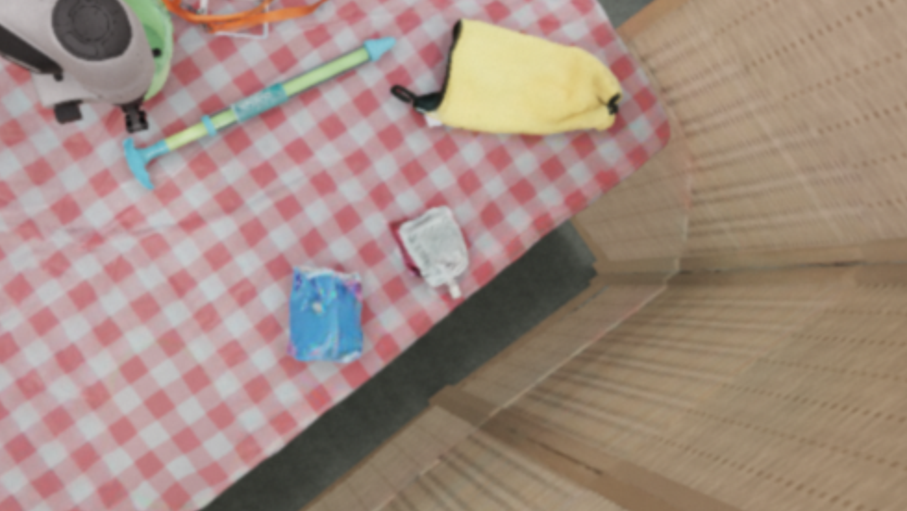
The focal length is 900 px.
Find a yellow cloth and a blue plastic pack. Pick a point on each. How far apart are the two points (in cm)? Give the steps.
Yellow cloth: at (480, 65), depth ≈ 131.0 cm
Blue plastic pack: at (319, 321), depth ≈ 122.6 cm
Gap across the image ≈ 43.5 cm
Depth gap = 131.0 - 122.6 = 8.4 cm
Distance = sqrt(gap across the image^2 + depth gap^2) = sqrt(43.5^2 + 8.4^2) = 44.3 cm
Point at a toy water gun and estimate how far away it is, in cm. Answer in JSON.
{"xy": [206, 126], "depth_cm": 123.6}
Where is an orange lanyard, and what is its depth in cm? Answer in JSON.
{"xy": [236, 12], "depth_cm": 127.3}
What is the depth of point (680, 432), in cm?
115.9
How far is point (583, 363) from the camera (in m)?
1.660
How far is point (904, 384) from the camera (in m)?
0.951
